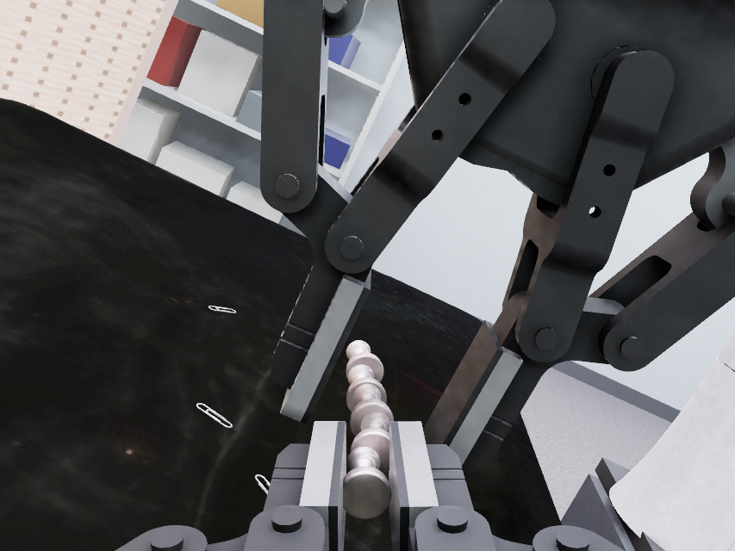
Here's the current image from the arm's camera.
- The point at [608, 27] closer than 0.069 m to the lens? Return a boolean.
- false
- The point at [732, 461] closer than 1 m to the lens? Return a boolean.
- true
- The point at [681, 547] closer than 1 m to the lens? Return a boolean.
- true
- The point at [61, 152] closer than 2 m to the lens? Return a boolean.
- true
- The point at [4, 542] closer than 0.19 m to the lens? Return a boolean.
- false
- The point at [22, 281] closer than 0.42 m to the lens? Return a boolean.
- false
